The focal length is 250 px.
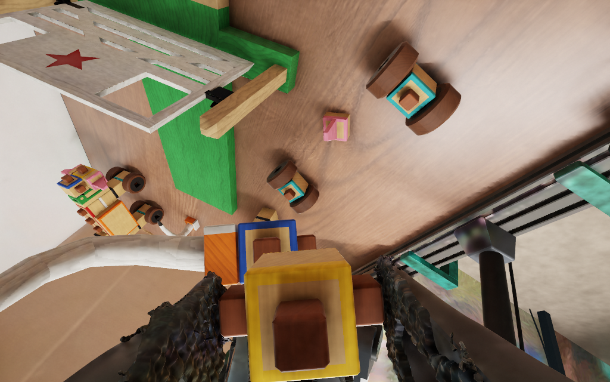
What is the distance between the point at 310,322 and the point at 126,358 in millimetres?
39

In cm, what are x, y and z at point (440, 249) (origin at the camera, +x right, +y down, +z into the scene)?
(21.0, 9.1, 39.3)

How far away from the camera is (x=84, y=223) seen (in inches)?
33.89

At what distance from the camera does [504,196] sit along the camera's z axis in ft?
0.96

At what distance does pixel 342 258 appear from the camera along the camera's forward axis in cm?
8.1

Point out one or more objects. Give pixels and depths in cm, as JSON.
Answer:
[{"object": "gate", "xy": [97, 66], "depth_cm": 23.4}, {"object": "yellow-edged block", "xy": [292, 338], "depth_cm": 6.1}]

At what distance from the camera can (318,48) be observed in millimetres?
282

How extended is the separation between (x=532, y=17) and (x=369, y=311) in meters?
0.27

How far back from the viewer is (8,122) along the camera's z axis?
0.49 m

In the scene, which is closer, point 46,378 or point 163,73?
point 163,73

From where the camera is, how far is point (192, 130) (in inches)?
16.71

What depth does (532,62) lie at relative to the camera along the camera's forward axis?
8.71 inches

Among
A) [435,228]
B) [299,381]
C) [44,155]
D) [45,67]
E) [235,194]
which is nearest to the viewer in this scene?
[299,381]

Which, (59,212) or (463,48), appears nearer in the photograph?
(463,48)

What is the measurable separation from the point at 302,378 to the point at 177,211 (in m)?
0.74

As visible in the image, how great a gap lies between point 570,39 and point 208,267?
0.32 m

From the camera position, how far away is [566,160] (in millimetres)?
247

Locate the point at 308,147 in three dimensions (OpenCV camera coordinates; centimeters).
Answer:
(0.6, -6.6, 38.0)
